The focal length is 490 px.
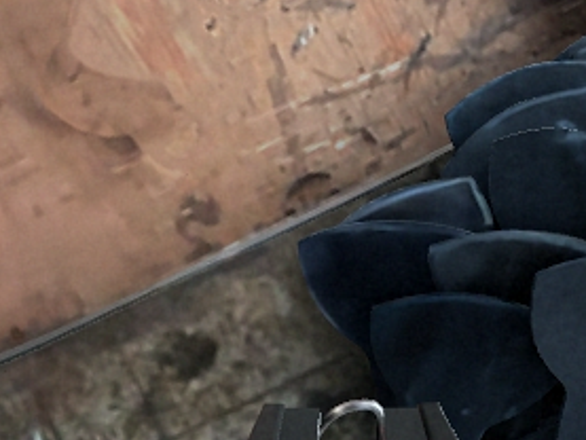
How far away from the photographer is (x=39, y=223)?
179 millimetres

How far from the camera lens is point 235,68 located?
0.164 metres

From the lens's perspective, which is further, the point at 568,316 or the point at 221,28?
the point at 221,28

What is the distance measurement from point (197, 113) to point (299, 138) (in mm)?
36

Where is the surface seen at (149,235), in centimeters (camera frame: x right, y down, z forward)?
(-4.9, 0.4, 17.7)

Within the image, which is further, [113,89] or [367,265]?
[113,89]

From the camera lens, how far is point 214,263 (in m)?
0.162

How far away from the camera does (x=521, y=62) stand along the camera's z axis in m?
0.156

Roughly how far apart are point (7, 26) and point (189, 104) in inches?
2.60

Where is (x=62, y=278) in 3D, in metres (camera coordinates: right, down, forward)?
(-0.078, 0.018, 0.182)

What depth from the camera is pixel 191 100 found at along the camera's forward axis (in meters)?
0.168

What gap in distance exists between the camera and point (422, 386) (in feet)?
0.495

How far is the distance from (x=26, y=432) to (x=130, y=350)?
0.138 feet

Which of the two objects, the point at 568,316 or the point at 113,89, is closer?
the point at 568,316

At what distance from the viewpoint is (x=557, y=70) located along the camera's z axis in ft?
0.426

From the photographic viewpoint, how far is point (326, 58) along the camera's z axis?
161 mm

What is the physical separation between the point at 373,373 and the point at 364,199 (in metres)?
0.053
